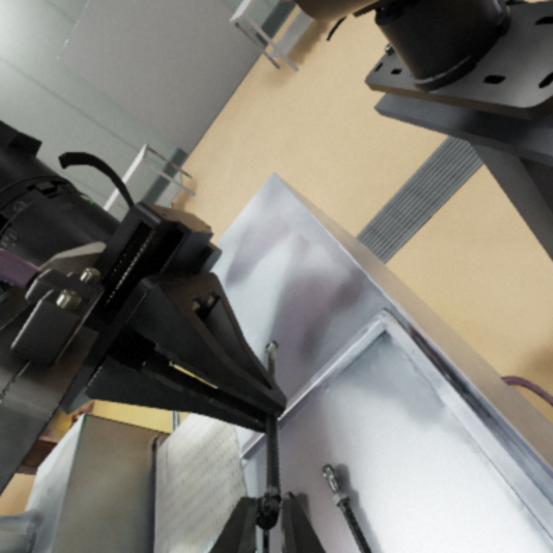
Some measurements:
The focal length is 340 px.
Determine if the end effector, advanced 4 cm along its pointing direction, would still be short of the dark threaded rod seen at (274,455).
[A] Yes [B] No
[B] No
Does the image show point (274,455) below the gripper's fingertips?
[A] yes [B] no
[B] no
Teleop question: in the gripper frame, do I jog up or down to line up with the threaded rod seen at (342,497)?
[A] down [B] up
[A] down
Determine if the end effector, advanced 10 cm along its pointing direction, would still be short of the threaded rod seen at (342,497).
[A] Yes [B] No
[B] No
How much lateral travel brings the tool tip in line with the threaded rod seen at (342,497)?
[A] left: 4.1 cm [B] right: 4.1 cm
[B] right: 4.1 cm
